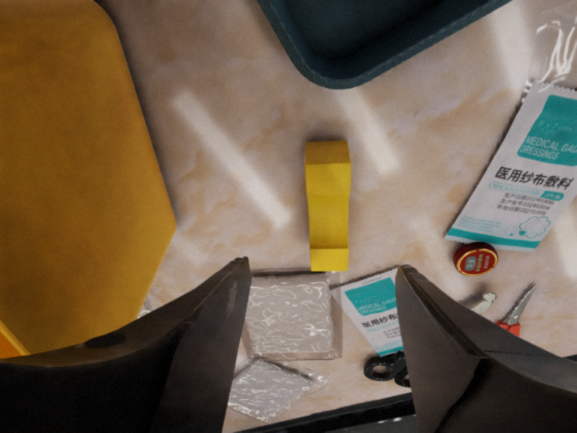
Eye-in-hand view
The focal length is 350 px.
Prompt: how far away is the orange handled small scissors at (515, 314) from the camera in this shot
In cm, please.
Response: Maybe 26.6 cm.

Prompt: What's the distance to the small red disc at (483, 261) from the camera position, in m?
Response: It's roughly 0.229 m from the lens.

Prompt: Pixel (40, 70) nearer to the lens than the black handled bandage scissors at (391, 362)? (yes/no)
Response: Yes

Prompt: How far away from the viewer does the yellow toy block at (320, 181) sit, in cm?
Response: Looks like 18.0 cm.

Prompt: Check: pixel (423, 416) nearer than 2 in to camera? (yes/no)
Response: No

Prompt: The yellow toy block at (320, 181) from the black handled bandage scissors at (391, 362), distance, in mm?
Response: Close to 211 mm.

